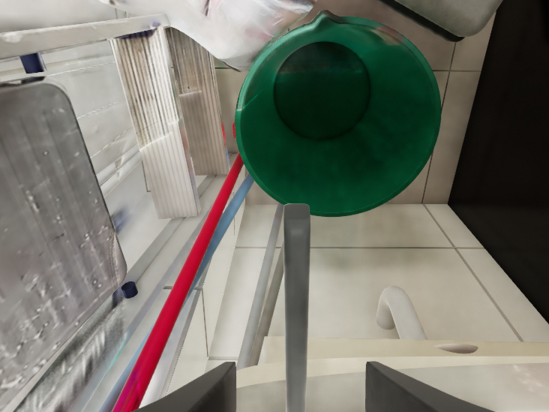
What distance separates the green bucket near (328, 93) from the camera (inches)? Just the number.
36.6

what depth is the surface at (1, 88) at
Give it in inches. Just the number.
11.2

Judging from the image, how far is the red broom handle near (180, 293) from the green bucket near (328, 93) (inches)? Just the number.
27.7

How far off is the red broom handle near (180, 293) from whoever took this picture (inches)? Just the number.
17.7

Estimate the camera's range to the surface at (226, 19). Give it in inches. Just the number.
20.4

